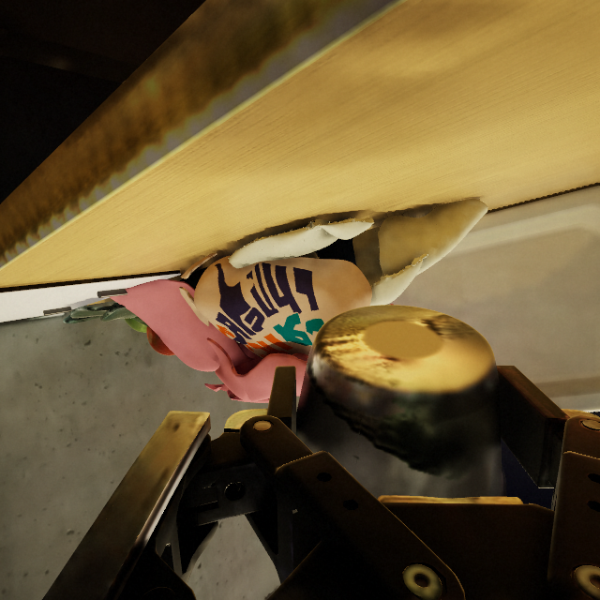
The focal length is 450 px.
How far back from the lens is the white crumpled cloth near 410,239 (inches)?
16.5 in
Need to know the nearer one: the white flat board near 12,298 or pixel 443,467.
pixel 443,467
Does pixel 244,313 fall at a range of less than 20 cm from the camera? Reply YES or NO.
NO
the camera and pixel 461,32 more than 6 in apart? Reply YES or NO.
NO
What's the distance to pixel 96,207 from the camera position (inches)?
8.1 in
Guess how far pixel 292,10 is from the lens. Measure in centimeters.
11.9 cm
